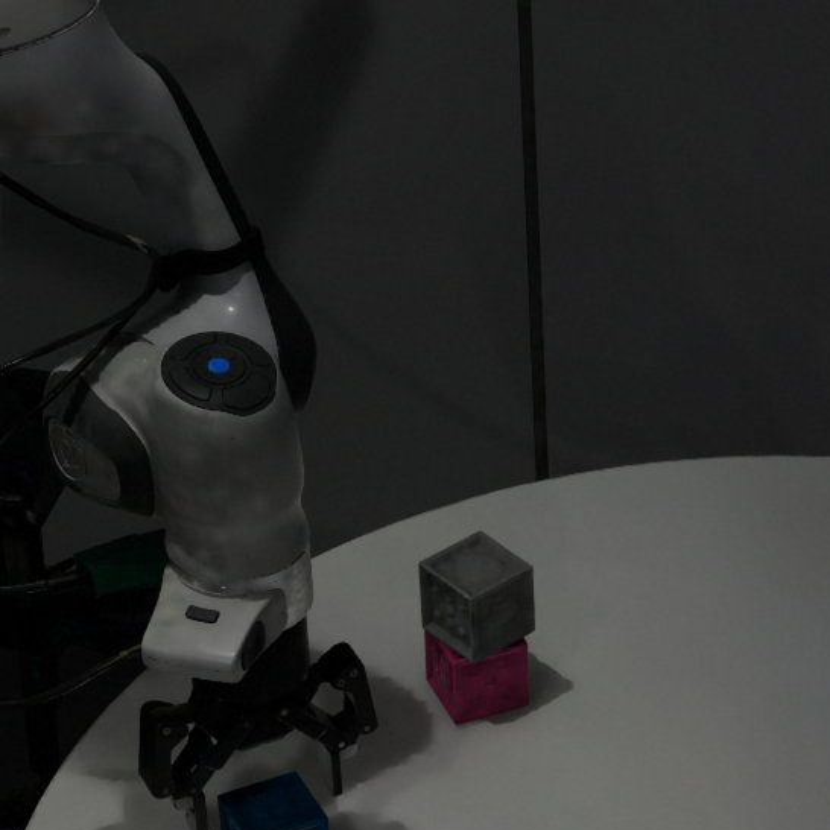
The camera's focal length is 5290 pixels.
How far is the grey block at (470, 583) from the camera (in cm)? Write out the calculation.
Physical size ≈ 7.6 cm
Opposite edges: (450, 545), (503, 647)
Size in the image = √((503 - 450)² + (647 - 545)²) = 115 px
Depth = focal length · physical size / size in the image = 5290 · 7.6 / 115 = 349.6 cm
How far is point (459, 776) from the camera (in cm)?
347.9
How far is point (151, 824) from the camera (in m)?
3.434
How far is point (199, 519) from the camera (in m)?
3.177
